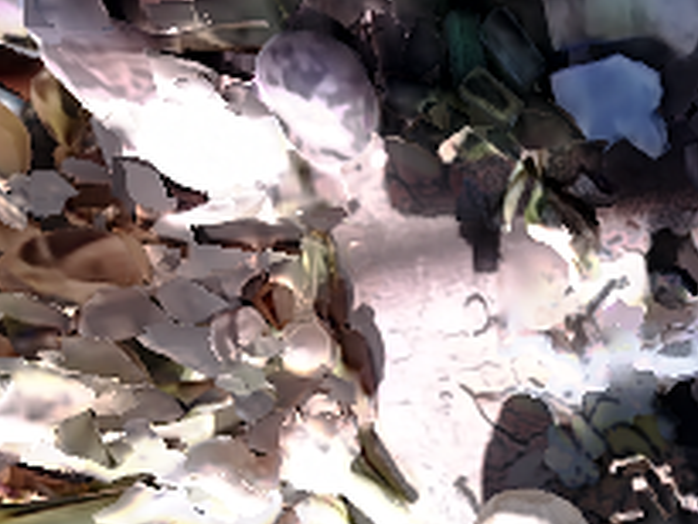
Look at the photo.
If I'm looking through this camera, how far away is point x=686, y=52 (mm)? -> 252mm
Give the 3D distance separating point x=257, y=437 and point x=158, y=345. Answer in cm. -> 5.6cm
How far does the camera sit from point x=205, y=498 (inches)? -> 9.7in
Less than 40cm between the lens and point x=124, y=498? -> yes
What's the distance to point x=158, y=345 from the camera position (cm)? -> 27.6cm
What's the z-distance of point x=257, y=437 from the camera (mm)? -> 254mm
